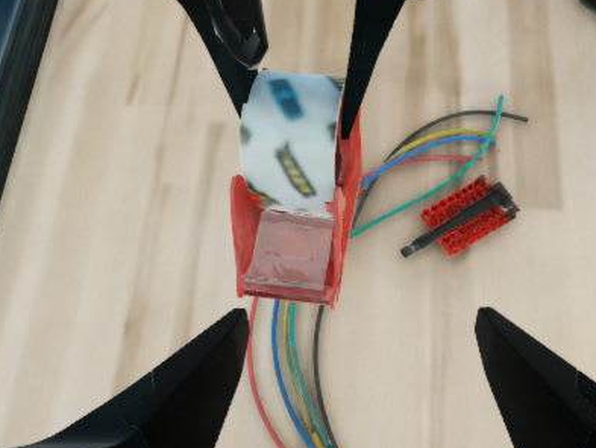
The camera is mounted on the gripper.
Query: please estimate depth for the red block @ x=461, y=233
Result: Approximately 0.276 meters
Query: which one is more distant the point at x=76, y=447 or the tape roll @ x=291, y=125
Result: The tape roll @ x=291, y=125
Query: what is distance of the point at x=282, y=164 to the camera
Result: Approximately 0.181 meters
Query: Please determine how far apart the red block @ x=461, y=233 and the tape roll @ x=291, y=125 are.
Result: Approximately 0.187 meters
